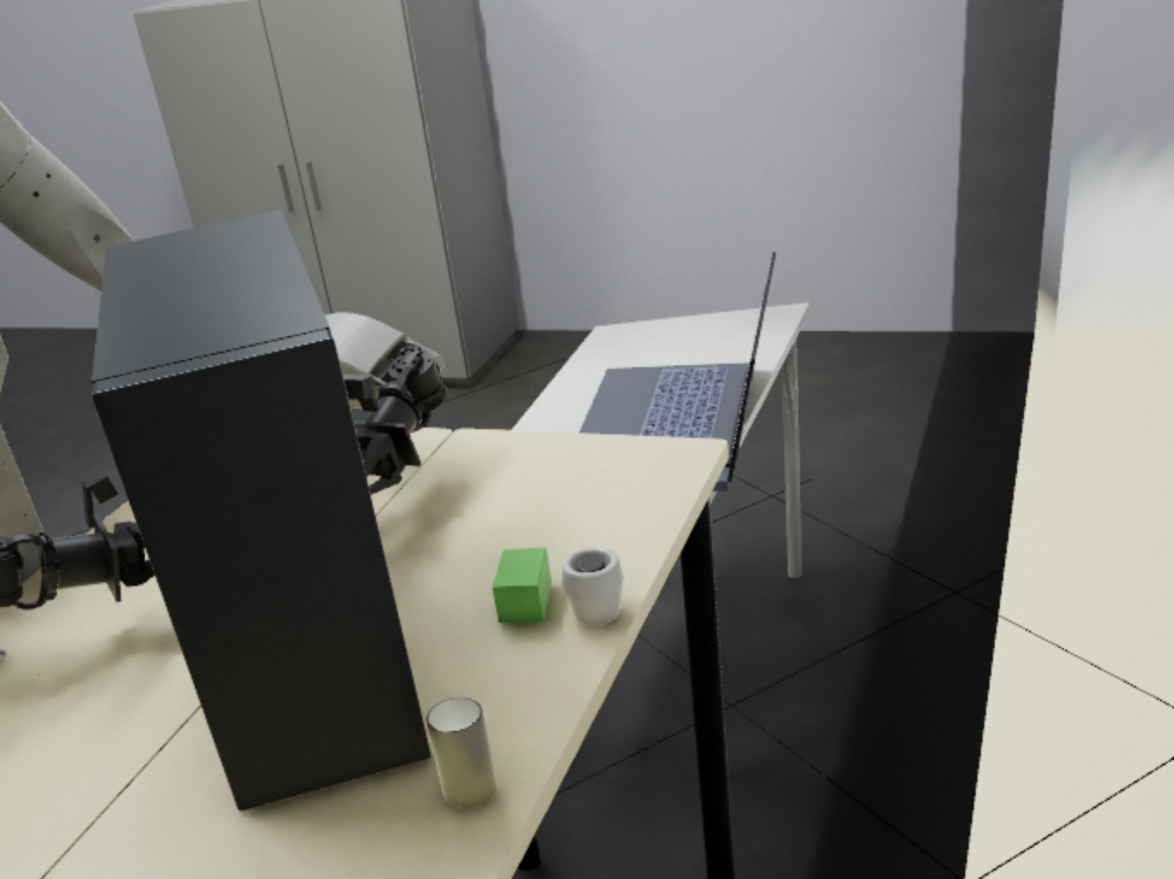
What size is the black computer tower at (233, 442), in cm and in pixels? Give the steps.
Actual size ≈ 57.2 cm
Edges: (175, 233), (330, 785)
Apparent size = sqrt((330 - 175)^2 + (785 - 233)^2) = 573 px
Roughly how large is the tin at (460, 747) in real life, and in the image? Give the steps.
Actual size ≈ 9.9 cm
Edges: (451, 698), (472, 806)
Apparent size = sqrt((472 - 451)^2 + (806 - 698)^2) = 110 px
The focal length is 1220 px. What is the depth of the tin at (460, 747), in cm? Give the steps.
Depth = focal length * actual size / apparent size = 1220 * 9.9 / 110 = 109.8 cm
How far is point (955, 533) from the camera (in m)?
2.812
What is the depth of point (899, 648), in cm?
248.1
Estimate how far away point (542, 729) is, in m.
1.171
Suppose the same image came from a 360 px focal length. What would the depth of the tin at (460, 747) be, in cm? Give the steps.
Depth = focal length * actual size / apparent size = 360 * 9.9 / 110 = 32.4 cm
